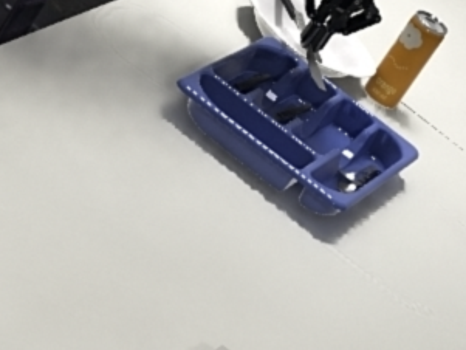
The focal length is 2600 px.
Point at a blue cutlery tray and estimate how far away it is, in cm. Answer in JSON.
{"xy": [344, 149], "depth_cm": 362.4}
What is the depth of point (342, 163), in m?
3.600
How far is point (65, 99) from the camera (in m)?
3.282
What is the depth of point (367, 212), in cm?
353.1
